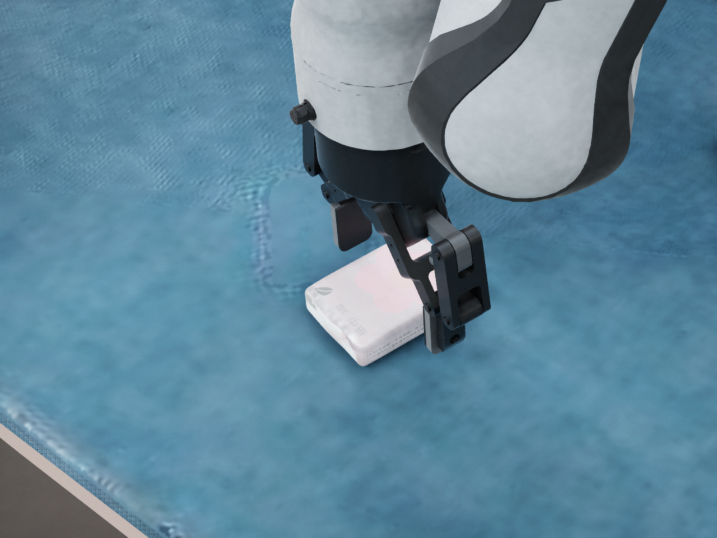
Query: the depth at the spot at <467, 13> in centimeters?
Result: 104.7cm
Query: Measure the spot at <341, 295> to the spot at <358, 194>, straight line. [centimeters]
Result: 12.1cm
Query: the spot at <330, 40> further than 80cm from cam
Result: yes
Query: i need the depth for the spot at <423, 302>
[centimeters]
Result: 127.5cm
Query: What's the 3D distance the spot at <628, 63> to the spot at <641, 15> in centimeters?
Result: 2.7cm
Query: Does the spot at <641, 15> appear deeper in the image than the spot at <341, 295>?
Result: no
